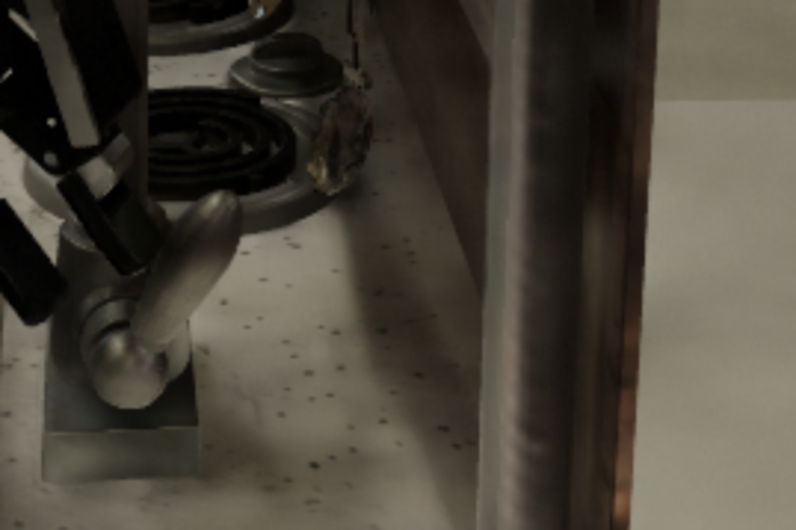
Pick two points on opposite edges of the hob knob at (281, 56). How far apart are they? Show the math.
Real size ≈ 3.5 cm
Opposite edges: (248, 56), (324, 56)
Size in the image = 324 - 248 = 76 px
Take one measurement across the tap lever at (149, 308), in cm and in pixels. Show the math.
Real size ≈ 7.4 cm
Opposite edges: (103, 396), (212, 192)
Size in the image = sqrt((212 - 103)^2 + (396 - 192)^2) = 231 px
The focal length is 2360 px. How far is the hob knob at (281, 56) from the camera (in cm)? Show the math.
Depth = focal length * real size / size in the image = 2360 * 3.5 / 76 = 108.7 cm
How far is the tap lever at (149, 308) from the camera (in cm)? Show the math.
Depth = focal length * real size / size in the image = 2360 * 7.4 / 231 = 75.6 cm
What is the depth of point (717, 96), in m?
2.527
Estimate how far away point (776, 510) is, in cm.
176.6
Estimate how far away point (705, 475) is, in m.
1.816
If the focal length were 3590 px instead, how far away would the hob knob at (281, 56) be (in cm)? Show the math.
Depth = focal length * real size / size in the image = 3590 * 3.5 / 76 = 165.3 cm
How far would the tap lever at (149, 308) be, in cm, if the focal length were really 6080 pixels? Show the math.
Depth = focal length * real size / size in the image = 6080 * 7.4 / 231 = 194.8 cm
